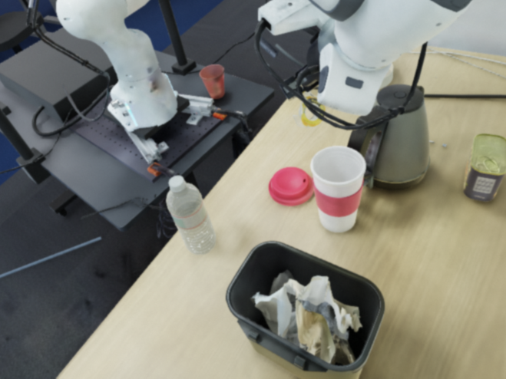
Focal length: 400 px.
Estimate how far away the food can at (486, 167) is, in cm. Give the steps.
Physical size ≈ 12.7 cm
Edge pixels: (477, 200), (496, 135)
Size in the image = √((496 − 477)² + (200 − 135)²) = 68 px
Depth = focal length × physical size / size in the image = 400 × 12.7 / 68 = 74.7 cm
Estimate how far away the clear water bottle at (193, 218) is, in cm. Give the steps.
Physical size ≈ 6.2 cm
Edge pixels: (175, 226), (207, 213)
Size in the image = √((207 − 175)² + (226 − 213)²) = 35 px
Depth = focal length × physical size / size in the image = 400 × 6.2 / 35 = 70.9 cm
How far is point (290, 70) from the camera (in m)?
2.588
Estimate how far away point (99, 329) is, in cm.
73.3
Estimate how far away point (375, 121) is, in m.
0.450
